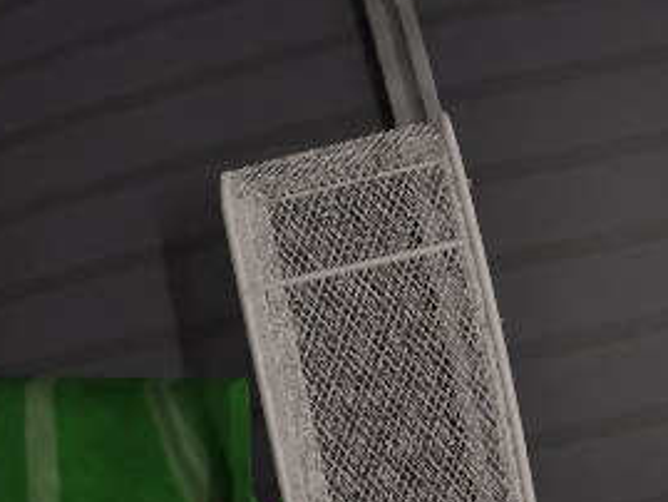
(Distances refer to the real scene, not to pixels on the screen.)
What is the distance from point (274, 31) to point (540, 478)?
337 mm

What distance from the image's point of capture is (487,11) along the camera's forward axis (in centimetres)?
49.8

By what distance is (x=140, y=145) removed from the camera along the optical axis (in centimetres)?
52.2

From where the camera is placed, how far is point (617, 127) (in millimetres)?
479

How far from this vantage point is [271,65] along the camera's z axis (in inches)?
20.26

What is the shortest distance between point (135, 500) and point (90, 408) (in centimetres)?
1.6

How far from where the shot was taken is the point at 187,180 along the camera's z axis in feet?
1.69

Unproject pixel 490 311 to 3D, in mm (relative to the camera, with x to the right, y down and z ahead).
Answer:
(70, 27, 347)

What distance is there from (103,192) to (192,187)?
65mm

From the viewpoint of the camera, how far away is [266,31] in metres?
0.52

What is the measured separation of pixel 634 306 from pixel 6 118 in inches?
17.83

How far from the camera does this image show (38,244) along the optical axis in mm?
526

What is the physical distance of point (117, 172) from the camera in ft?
1.71

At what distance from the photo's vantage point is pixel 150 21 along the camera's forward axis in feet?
1.74

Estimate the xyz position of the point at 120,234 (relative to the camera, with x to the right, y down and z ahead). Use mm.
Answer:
(-143, -12, 517)

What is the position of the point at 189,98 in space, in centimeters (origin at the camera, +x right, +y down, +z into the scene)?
(-9.6, -10.4, 52.0)
